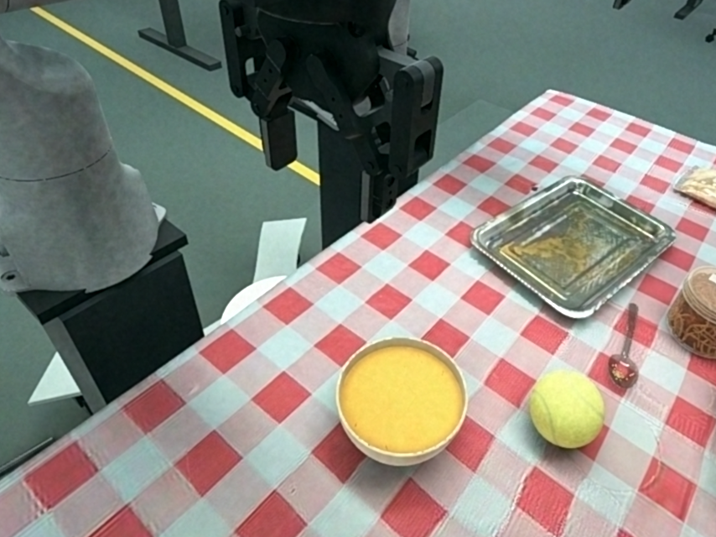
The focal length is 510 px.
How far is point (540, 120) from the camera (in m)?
0.98
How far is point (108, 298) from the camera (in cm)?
57.5
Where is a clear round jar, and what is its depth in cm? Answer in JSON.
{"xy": [689, 334], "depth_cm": 57.1}
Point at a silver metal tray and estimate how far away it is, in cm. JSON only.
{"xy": [586, 263], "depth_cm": 67.7}
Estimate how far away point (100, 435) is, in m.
0.45
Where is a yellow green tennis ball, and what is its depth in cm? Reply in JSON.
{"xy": [557, 419], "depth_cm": 44.5}
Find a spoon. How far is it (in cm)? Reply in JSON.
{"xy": [630, 331], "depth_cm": 58.4}
